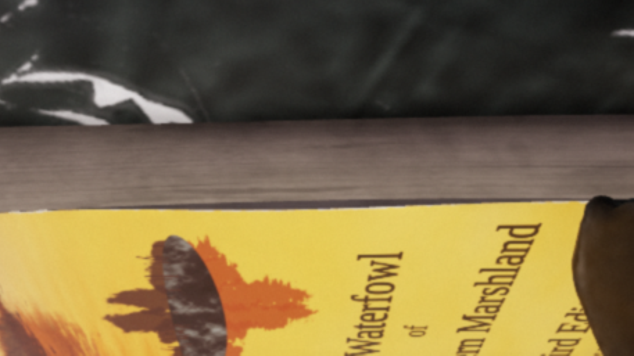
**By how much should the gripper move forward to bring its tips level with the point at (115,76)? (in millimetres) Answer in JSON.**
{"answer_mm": 41}

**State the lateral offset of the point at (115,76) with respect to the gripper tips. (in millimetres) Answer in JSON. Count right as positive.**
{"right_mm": -30}

